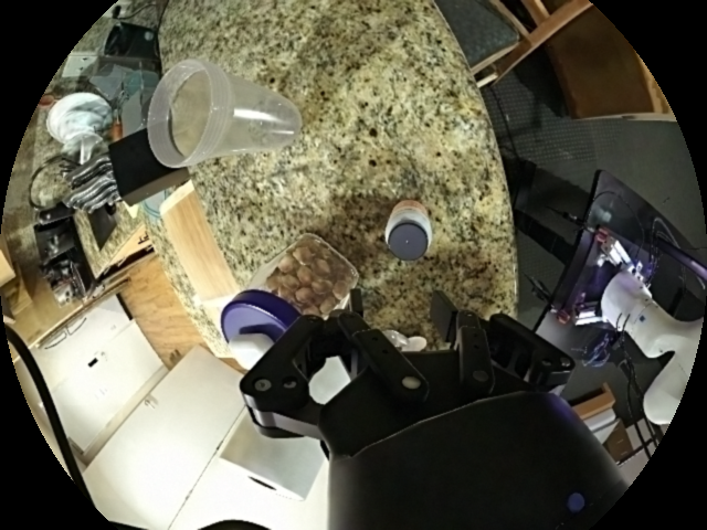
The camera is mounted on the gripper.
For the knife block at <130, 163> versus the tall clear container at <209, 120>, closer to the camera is the tall clear container.
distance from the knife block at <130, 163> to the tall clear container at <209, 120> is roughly 40 centimeters
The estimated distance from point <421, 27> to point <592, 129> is 148 centimeters.
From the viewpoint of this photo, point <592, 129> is 76 centimeters away.
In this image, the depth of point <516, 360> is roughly 10 centimeters.
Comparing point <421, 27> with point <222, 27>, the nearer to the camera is point <421, 27>.
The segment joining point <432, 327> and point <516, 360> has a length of 30 centimeters.
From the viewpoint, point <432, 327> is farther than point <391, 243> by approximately 15 centimeters.
